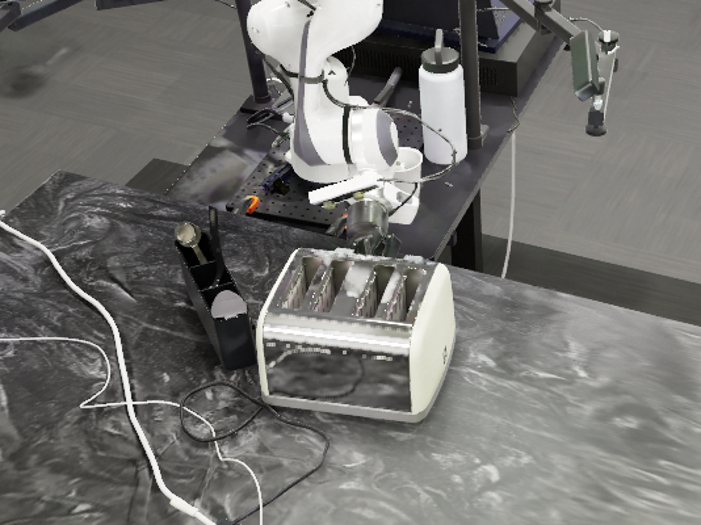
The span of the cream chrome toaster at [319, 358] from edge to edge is 0.33 m.
